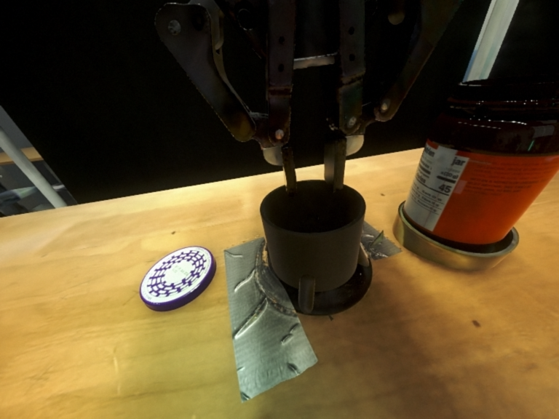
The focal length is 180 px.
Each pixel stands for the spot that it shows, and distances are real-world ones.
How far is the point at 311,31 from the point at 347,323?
0.558ft

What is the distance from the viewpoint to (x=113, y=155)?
1.765ft

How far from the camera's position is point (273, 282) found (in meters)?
0.151

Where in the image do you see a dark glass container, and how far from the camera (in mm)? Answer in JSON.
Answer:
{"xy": [477, 147], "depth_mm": 111}

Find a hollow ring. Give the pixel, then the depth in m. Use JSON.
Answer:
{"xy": [474, 262], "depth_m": 0.140}

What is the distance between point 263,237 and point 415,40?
187mm

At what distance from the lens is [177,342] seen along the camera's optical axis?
12.9 cm

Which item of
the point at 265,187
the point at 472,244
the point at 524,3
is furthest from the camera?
the point at 524,3

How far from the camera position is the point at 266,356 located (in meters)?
0.116

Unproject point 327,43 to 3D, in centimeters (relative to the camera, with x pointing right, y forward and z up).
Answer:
(2.2, 8.4, 7.7)

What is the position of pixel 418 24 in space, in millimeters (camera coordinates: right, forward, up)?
(62, 81, 83)

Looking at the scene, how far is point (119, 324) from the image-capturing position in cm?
14.4

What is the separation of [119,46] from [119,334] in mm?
595

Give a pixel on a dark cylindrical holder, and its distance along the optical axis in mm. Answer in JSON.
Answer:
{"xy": [337, 257], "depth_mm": 122}

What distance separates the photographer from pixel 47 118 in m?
0.447

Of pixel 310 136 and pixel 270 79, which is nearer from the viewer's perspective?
pixel 270 79

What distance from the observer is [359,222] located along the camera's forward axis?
0.384 feet

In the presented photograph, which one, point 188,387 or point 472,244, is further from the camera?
point 472,244

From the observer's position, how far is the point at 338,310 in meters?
0.132

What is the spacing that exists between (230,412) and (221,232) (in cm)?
16.0
